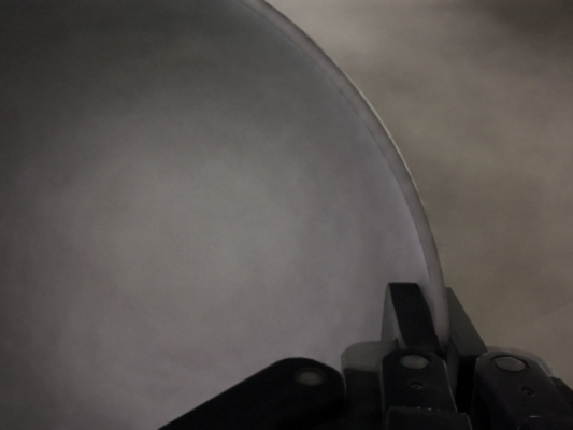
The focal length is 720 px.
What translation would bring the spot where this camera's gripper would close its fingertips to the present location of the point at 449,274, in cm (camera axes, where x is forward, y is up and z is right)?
(9.1, 0.5, 2.9)

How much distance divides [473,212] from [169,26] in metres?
0.126

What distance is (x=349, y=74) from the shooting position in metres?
0.252

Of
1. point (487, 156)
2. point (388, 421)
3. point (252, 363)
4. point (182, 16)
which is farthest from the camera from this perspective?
point (487, 156)

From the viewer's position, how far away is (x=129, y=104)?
0.689 ft

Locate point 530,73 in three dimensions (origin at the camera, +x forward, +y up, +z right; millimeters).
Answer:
(237, 47, 81)

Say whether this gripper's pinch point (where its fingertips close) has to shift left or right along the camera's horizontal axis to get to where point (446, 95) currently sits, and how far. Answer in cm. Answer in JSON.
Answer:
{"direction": "right", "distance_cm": 2.4}

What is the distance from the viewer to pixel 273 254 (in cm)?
21.3

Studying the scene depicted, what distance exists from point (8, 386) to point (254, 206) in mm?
99

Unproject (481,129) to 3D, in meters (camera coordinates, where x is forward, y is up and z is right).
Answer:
(0.245, 0.029, 0.067)

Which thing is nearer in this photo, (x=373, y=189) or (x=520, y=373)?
(x=520, y=373)

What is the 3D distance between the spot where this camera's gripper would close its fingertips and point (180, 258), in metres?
0.083

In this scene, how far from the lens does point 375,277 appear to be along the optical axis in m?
0.197

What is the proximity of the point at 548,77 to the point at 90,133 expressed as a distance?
149 mm

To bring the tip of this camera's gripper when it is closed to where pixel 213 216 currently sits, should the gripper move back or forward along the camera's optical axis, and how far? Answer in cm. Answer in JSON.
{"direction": "forward", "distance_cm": 4.5}

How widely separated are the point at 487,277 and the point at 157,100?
133 mm

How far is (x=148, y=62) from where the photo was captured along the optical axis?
0.202 metres

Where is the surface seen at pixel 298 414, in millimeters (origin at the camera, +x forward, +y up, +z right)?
(111, -31, 2)

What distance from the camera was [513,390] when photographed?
4.55 inches

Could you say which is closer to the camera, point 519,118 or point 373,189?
point 373,189

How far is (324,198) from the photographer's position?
0.661ft

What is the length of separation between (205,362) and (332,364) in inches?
1.70

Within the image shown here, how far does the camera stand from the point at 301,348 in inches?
8.51

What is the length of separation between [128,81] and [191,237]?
50 millimetres

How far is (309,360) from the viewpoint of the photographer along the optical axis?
0.124m

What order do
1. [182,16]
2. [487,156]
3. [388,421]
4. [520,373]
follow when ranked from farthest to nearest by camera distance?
1. [487,156]
2. [182,16]
3. [520,373]
4. [388,421]
